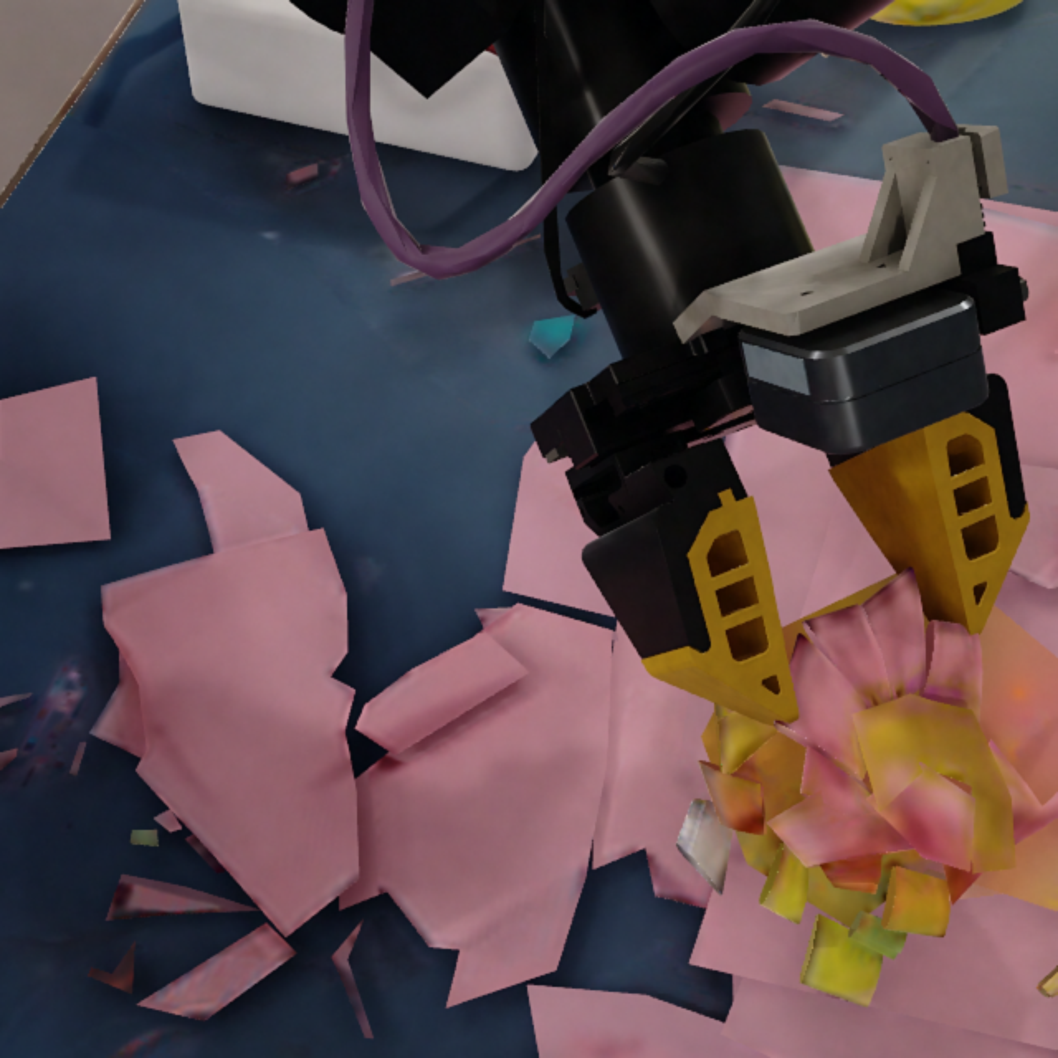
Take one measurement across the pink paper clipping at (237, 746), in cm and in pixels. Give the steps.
True size ≈ 6.2 cm
Edges: (135, 769), (347, 723)
Apparent size = √((347 - 135)² + (769 - 723)²) = 217 px
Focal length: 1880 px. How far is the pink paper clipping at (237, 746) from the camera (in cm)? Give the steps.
Distance from the camera = focal length × true size / apparent size = 1880 × 6.2 / 217 = 53.7 cm
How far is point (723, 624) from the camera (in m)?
0.458
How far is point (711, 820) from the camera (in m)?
0.488
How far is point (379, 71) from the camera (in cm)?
66.6
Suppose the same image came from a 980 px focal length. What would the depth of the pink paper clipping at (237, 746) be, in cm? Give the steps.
Distance from the camera = focal length × true size / apparent size = 980 × 6.2 / 217 = 28.0 cm
